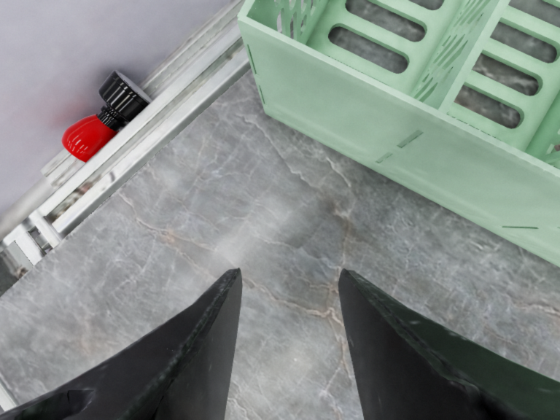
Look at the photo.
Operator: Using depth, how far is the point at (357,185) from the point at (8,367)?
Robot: The point at (8,367) lies at a distance from the point at (357,185) of about 28.8 centimetres.
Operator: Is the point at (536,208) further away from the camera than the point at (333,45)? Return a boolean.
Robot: false
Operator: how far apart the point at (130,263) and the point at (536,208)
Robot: A string stretched from the point at (130,263) to the point at (536,208) would measure 23.4 centimetres.
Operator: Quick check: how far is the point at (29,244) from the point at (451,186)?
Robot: distance from the point at (29,244) to the point at (451,186) is roughly 30.5 centimetres
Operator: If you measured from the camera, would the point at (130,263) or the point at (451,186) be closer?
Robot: The nearer to the camera, of the point at (130,263) and the point at (451,186), is the point at (451,186).
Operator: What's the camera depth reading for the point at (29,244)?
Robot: From where the picture was taken, the point at (29,244) is about 21.4 centimetres away.
